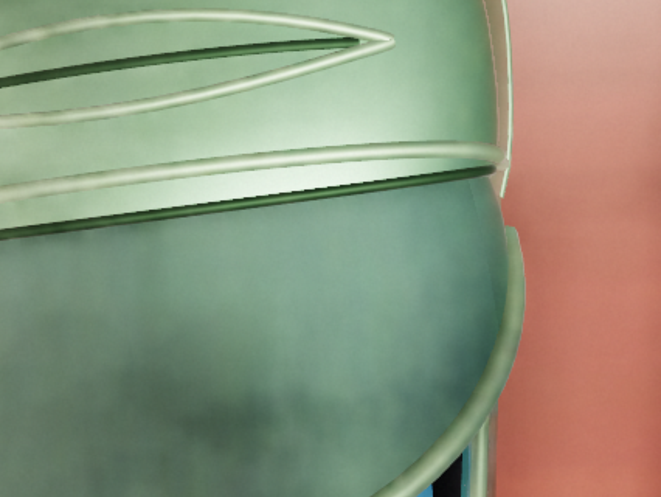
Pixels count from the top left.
Please report how much more distance separates the camera from the point at (616,33) than from the point at (118,260).
Options: 0.284 meters | 0.143 meters | 0.036 meters | 0.072 meters

0.072 meters

camera to the point at (397,24) distance pls
Options: 0.063 meters | 0.136 meters

0.136 meters

I need to know: is the point at (439,326) nearer the camera than the point at (633,390) is?
Options: No | Yes

Yes

How far into the scene is the point at (287,460), counting from the camera?
Options: 0.258 meters | 0.126 meters | 0.061 meters

0.126 meters

Estimate how far from the lens the point at (503,267) is.
Options: 0.823 meters | 0.251 meters | 0.455 meters | 0.139 meters

0.139 meters

How long would a straight line from the point at (503,267) to the point at (287,460) be?
Options: 0.009 meters | 0.016 meters | 0.005 meters | 0.030 meters

0.030 meters

